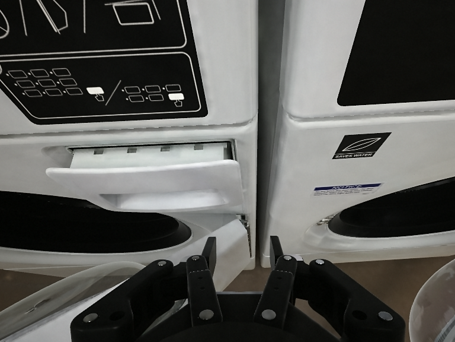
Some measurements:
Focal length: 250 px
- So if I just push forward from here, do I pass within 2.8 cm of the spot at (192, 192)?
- No.
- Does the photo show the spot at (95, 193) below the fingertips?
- No.
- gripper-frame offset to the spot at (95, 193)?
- Left: 11.9 cm, up: 4.2 cm, forward: 0.8 cm.
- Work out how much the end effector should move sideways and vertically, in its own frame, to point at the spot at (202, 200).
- Left: 4.0 cm, up: 2.6 cm.
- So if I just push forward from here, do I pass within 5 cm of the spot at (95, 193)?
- No.
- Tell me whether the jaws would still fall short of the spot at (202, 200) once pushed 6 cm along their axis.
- No.
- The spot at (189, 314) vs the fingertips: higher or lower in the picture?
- Lower.
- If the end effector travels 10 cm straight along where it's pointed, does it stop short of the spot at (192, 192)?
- No.
